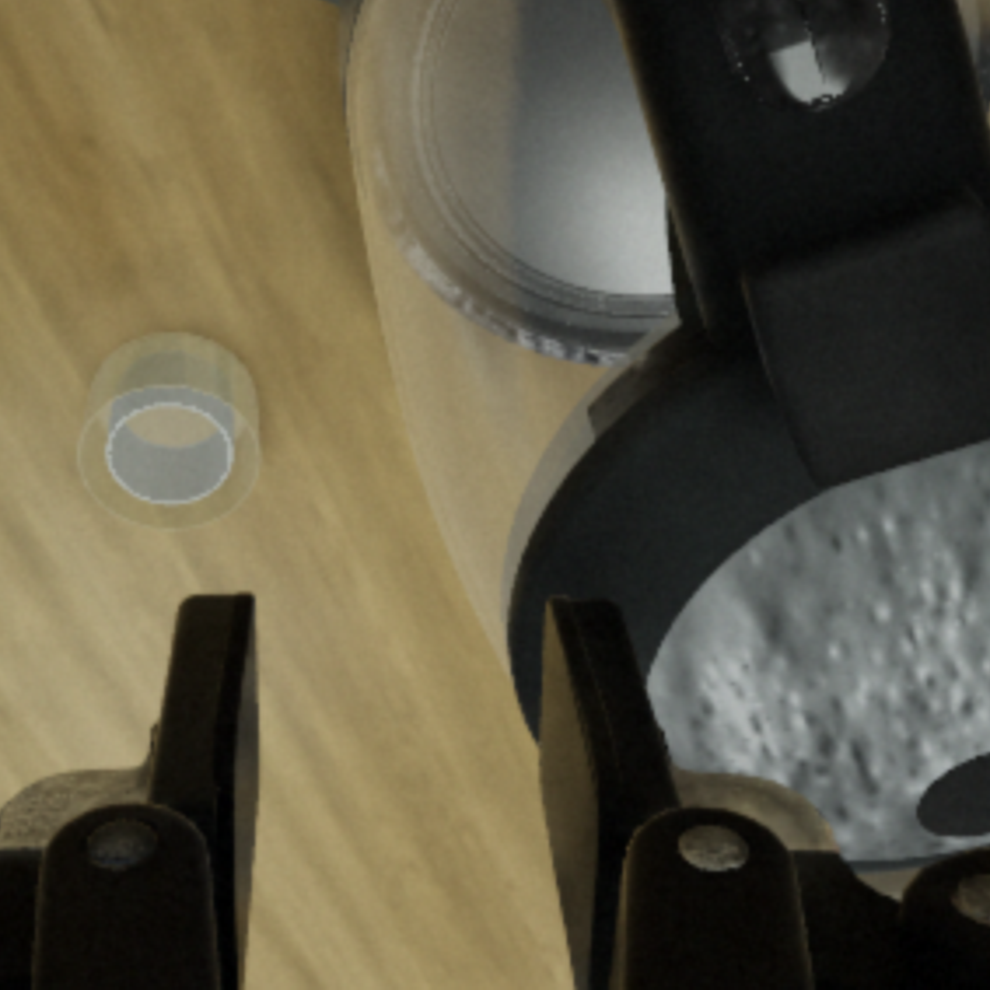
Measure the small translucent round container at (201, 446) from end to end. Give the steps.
Real span: about 5.7 cm
Edges: (169, 332), (169, 531)
Span in the image = 531 - 332 = 199 px
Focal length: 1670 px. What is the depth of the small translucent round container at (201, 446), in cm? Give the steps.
Depth = focal length * real span / span in the image = 1670 * 5.7 / 199 = 47.8 cm
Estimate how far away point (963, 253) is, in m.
0.19
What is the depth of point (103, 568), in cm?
51.5
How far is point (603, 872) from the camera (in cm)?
12.9
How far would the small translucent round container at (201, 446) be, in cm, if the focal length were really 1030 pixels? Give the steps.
Depth = focal length * real span / span in the image = 1030 * 5.7 / 199 = 29.5 cm
